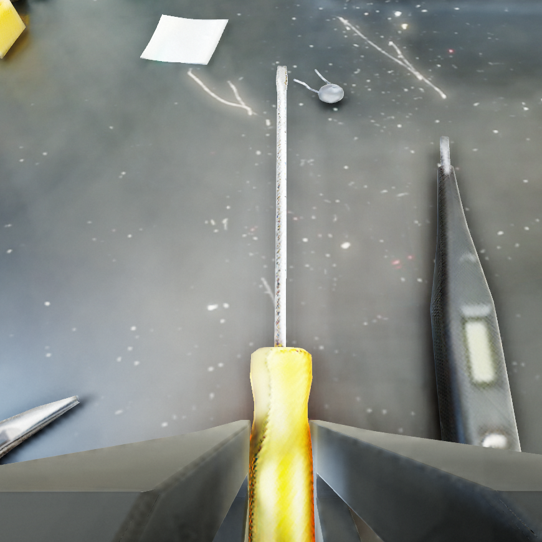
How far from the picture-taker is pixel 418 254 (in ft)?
0.43

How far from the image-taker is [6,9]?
0.519ft

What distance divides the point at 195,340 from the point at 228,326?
0.01 metres

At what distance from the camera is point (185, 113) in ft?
0.50

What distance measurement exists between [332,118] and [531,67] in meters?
0.09

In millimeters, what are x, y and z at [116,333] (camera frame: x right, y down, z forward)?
(-49, 20, 121)

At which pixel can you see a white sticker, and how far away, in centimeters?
(187,35), 16.7 centimeters

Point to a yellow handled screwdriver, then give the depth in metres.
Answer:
(283, 500), 0.080 metres

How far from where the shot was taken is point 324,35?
169 mm

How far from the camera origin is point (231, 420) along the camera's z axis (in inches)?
4.42

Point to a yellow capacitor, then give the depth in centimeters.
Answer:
[6,25], 16.0 centimeters

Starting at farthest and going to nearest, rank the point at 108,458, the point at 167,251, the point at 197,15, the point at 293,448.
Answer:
the point at 197,15 → the point at 167,251 → the point at 293,448 → the point at 108,458

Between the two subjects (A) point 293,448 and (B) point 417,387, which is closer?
(A) point 293,448

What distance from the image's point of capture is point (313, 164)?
145mm

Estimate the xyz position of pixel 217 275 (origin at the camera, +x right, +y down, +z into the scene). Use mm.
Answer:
(-18, 1, 129)

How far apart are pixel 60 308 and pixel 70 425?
0.121ft

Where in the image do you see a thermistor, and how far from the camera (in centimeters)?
[333,95], 15.0 centimeters

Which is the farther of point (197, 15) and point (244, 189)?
point (197, 15)

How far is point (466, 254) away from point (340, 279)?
0.04 m

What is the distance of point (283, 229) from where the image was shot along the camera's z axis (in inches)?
4.33

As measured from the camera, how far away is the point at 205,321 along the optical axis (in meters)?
0.12
